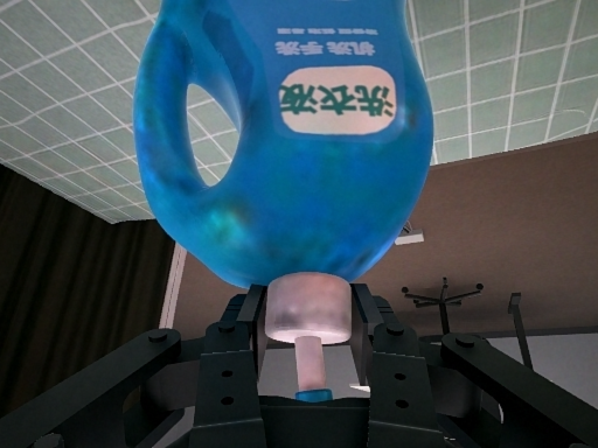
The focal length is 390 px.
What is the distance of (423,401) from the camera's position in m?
0.076

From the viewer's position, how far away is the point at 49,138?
446mm

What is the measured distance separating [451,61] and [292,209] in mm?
282

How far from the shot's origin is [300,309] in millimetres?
132

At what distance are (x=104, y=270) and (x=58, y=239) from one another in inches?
4.02

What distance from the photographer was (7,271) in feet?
2.092

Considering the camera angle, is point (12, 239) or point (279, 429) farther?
point (12, 239)

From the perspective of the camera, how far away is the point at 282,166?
0.452 feet

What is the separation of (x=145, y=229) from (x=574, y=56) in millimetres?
624

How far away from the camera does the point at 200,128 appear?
42.7 cm

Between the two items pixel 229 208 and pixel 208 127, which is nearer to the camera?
pixel 229 208

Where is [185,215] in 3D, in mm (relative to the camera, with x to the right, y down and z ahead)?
(-43, -3, 149)

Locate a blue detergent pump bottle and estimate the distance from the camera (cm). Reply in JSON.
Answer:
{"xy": [359, 114], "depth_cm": 14.4}

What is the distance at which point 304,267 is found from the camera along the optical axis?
0.138m

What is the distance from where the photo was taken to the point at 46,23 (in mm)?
315

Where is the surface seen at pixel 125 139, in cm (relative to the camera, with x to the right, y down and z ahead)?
(-19.7, -9.6, 44.5)

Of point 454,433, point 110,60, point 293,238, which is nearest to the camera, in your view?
point 454,433

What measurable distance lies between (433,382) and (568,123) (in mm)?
415
